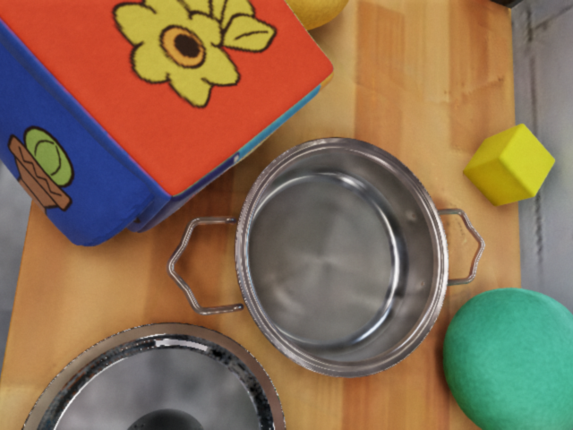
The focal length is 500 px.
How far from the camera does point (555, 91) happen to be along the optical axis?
0.891 feet

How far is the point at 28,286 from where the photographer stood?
0.19m

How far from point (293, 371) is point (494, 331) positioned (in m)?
0.09

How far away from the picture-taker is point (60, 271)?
0.19 metres

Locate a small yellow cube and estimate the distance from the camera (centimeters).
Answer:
(516,149), 25.2 centimeters

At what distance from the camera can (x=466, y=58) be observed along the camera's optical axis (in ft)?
0.95

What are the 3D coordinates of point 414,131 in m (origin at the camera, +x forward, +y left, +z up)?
(0.267, -0.070, 0.046)

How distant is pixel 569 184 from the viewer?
0.837 feet

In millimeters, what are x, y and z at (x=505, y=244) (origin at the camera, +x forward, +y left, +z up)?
(277, -125, -17)

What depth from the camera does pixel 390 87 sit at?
26.7 cm

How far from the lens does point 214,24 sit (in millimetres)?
151

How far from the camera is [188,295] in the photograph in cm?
18.5

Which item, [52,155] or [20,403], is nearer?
[52,155]

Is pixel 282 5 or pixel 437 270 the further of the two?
pixel 437 270

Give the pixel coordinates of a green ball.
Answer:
(508, 375)

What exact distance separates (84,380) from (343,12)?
0.21m

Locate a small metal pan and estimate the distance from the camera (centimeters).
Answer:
[337,253], 23.5 centimeters

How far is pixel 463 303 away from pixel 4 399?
210 millimetres

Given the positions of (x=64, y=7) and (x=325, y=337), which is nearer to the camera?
(x=64, y=7)

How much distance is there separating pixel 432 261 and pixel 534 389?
67 mm
